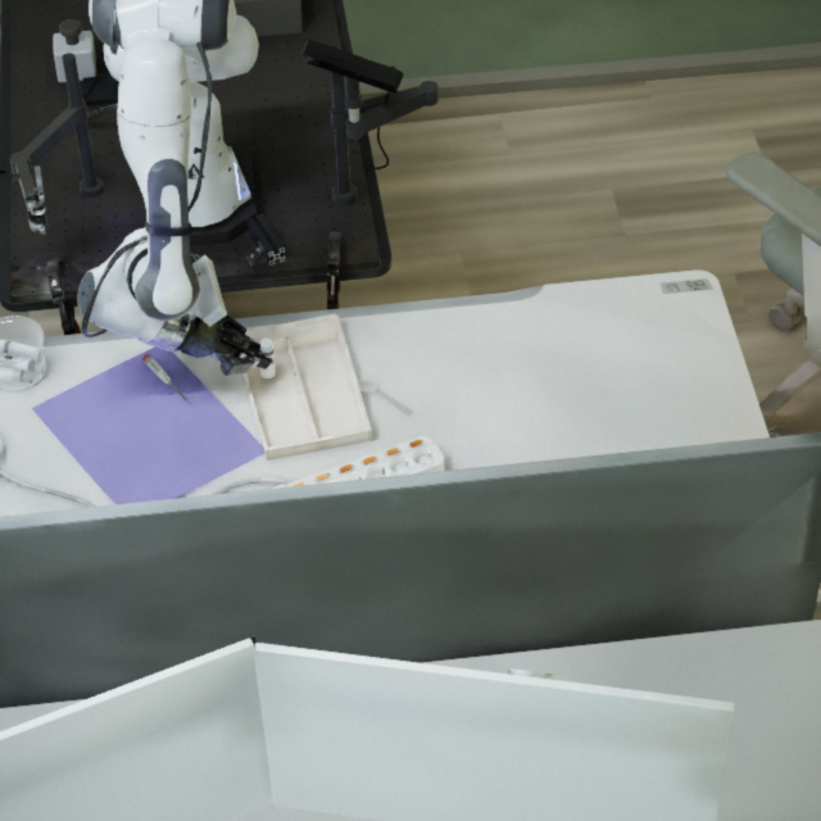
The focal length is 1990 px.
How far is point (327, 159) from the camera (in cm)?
371.5
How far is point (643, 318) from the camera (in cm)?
345.3
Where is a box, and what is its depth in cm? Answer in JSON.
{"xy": [316, 370], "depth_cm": 338.0}
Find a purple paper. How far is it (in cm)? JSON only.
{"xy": [154, 431], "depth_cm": 329.3}
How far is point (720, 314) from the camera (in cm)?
345.5
